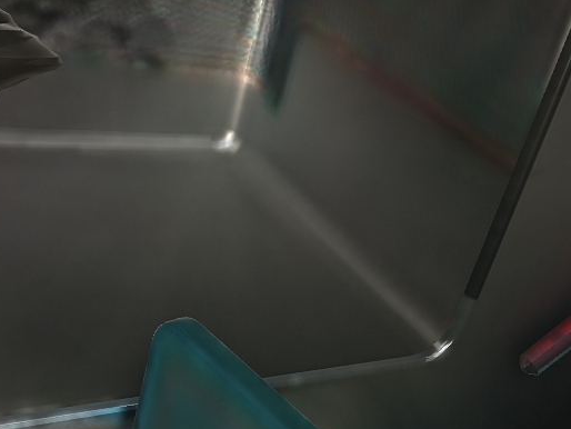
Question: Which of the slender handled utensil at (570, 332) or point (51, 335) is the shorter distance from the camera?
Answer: Point (51, 335)

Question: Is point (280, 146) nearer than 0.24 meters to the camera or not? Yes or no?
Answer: No

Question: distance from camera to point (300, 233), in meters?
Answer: 0.360 meters

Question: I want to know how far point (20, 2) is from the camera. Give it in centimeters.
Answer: 33.3 centimeters

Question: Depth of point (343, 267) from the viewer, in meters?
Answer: 0.337 meters

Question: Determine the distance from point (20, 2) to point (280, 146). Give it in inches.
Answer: 5.8 inches

